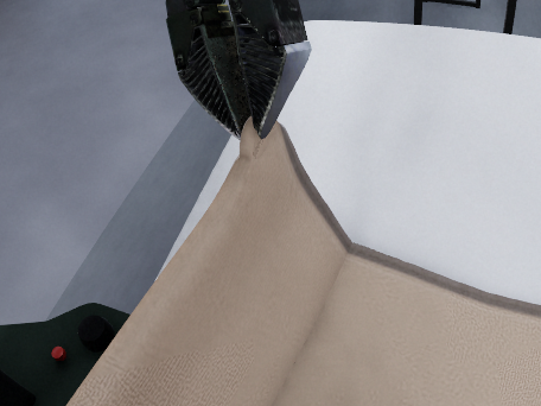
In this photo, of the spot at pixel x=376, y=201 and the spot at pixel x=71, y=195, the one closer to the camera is the spot at pixel x=376, y=201.
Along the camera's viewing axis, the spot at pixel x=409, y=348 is 26.9 cm out.
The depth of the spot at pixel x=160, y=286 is 20.6 cm.
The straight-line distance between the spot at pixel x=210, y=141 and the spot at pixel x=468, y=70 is 129.8 cm.
